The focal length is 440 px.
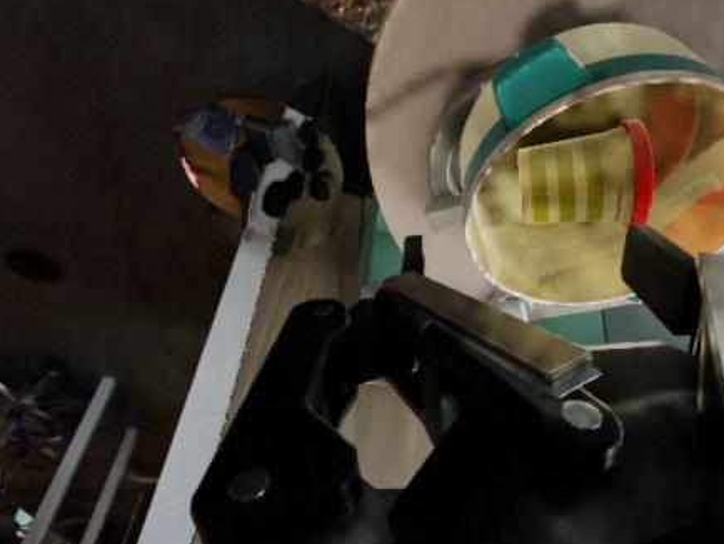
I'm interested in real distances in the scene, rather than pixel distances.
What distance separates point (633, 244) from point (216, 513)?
14.0 centimetres

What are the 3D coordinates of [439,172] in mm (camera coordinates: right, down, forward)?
(46, -59, 252)

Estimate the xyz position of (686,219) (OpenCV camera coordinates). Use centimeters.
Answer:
(16.3, -2.6, 19.9)

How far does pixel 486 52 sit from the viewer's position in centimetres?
20.8

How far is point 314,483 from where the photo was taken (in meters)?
0.067

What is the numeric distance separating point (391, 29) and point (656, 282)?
16.3 cm

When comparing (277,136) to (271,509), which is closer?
(271,509)

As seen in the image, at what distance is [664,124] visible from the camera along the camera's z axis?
0.647 feet

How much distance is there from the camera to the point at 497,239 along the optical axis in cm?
23.1

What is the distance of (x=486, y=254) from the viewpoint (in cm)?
21.3

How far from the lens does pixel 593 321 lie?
130.7 cm

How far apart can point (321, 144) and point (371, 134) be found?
1.032 meters

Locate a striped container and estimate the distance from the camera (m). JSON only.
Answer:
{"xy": [573, 187], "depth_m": 0.186}

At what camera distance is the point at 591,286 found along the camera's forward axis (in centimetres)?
22.1

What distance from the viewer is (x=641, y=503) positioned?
0.058 meters

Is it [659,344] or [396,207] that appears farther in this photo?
[396,207]

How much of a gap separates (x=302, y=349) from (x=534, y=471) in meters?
0.051

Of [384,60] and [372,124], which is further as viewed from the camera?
[372,124]
